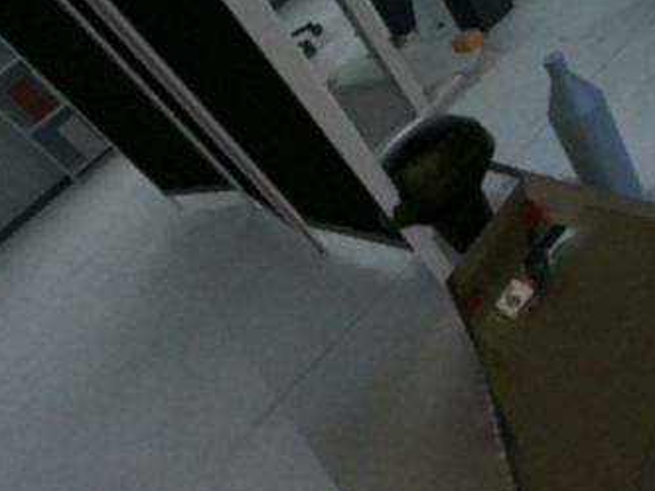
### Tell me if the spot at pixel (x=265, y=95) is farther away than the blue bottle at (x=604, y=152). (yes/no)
Yes.

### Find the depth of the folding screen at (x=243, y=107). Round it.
Approx. 1.04 m.

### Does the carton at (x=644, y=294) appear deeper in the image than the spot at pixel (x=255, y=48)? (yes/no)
No.

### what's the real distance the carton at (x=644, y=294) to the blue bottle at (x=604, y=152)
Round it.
Approx. 0.25 m.

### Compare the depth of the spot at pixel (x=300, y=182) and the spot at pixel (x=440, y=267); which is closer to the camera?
The spot at pixel (x=440, y=267).

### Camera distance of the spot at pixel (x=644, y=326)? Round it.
Approx. 0.60 m.

